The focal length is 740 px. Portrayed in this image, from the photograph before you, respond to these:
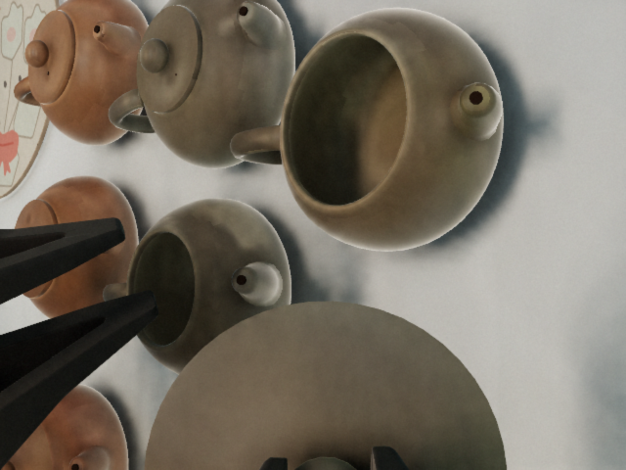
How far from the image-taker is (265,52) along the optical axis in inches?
11.39

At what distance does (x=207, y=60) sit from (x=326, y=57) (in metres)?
0.05

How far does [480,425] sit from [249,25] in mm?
200

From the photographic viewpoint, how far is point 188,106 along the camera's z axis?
29.7 cm

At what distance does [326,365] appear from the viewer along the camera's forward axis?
11.6cm

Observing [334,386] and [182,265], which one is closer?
[334,386]

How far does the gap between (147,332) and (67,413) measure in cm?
8.4

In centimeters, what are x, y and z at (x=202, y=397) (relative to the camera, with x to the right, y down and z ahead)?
(-1.7, 2.6, 11.7)

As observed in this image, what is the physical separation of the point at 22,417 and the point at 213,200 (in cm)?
13.6

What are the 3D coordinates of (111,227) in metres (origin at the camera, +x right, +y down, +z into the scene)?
(-0.056, -0.002, 0.205)

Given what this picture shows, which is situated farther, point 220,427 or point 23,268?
point 23,268

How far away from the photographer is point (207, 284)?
0.911 feet

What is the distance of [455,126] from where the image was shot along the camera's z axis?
21.5cm

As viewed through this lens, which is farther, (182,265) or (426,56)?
(182,265)

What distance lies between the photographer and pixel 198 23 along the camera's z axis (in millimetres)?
291

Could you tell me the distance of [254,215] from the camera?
0.30 m

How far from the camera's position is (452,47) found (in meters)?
0.22
